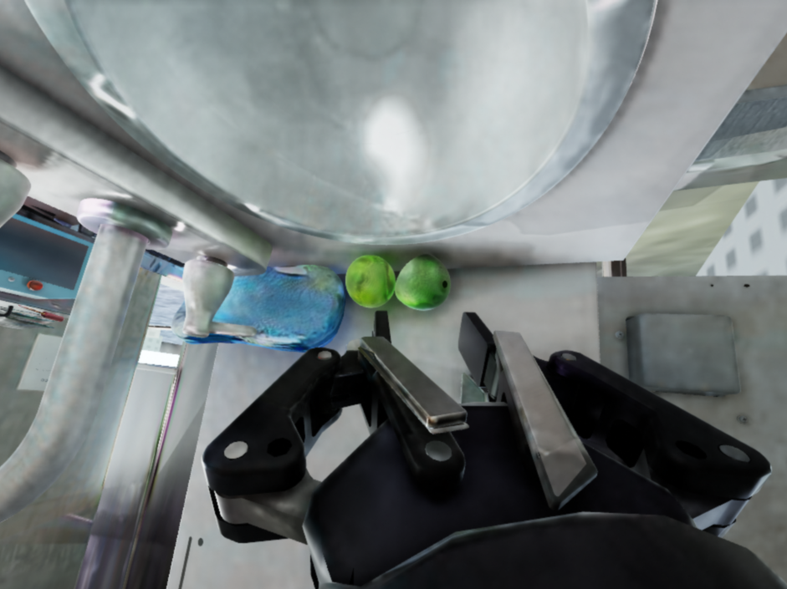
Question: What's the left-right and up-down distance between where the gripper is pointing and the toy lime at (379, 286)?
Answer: 2.2 cm left, 1.1 cm up.

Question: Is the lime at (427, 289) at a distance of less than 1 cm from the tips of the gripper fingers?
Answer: Nope.

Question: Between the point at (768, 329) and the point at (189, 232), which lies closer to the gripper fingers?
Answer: The point at (189, 232).

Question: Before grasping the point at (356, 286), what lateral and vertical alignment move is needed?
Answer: 3.6 cm left, 1.1 cm up.

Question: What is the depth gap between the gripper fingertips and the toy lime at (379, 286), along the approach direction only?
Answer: 3.1 cm.

